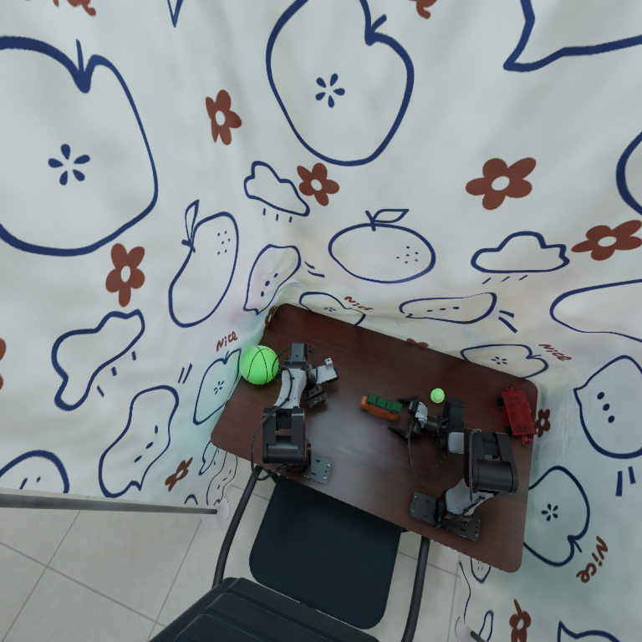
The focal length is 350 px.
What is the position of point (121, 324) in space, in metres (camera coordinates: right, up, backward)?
(-0.367, -0.007, -0.645)

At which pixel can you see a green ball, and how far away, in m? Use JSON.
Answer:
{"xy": [259, 365], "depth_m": 1.171}

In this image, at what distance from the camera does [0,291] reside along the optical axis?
18.03 inches

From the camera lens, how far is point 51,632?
60.12 inches

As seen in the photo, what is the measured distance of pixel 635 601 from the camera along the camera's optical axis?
2.278ft

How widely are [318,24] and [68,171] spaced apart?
0.429 m

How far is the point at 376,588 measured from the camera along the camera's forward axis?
1.184 metres

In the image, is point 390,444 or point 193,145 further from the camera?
point 390,444

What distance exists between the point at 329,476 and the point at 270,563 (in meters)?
0.429

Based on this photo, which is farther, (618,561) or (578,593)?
(578,593)

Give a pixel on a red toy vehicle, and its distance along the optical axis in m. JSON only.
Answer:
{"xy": [525, 420], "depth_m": 1.136}

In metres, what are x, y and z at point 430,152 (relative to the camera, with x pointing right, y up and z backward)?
(0.204, 0.313, -0.650)

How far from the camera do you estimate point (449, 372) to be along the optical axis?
4.159 ft

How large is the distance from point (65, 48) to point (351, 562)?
1473 millimetres

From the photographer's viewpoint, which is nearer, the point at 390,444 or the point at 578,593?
the point at 578,593

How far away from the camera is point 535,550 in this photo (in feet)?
3.389

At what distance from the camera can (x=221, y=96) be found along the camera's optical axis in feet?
2.289

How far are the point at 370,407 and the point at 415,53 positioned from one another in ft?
3.020

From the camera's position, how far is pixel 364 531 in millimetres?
1267
